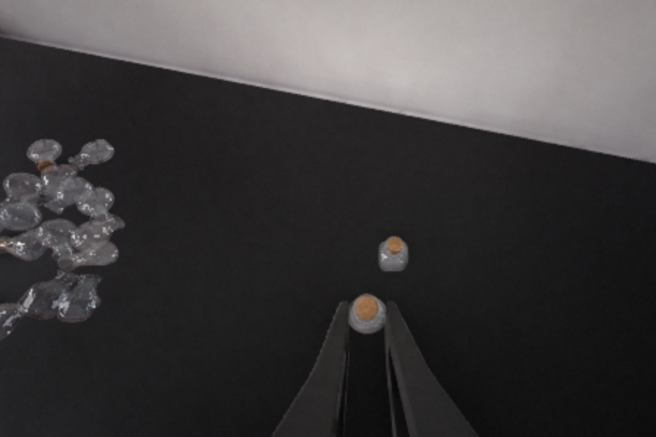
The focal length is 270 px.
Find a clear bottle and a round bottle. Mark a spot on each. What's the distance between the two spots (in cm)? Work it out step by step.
Clear bottle: at (386, 263), depth ≈ 14.3 cm
Round bottle: at (101, 229), depth ≈ 16.8 cm
Offset in the image plane ≈ 17.3 cm
Depth offset = 16.8 - 14.3 = 2.5 cm
Distance = sqrt(offset in the image plane^2 + depth offset^2) = sqrt(17.3^2 + 2.5^2) = 17.5 cm
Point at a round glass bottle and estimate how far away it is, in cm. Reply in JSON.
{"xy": [21, 186], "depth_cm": 18.1}
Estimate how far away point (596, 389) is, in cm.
12.6
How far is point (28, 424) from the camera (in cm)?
12.9
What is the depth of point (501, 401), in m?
0.12
